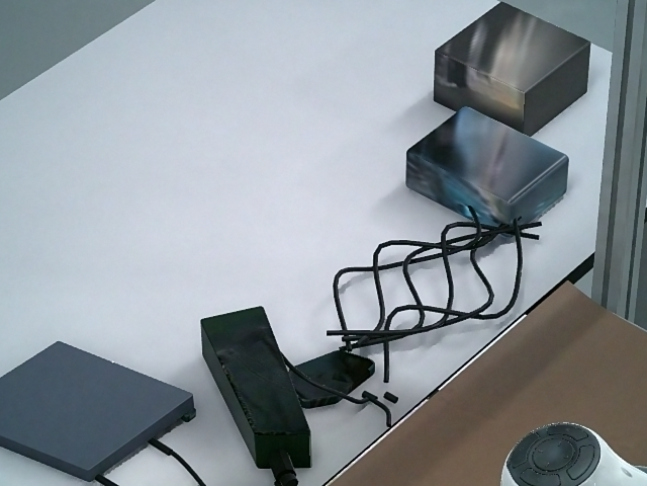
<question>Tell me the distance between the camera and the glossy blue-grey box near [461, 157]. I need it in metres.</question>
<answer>2.98 metres.</answer>
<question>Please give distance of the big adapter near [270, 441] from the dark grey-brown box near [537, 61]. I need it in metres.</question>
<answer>0.70 metres.</answer>
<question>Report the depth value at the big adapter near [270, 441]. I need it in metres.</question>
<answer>2.64 metres.</answer>
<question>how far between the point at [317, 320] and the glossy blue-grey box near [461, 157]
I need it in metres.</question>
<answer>0.29 metres.</answer>
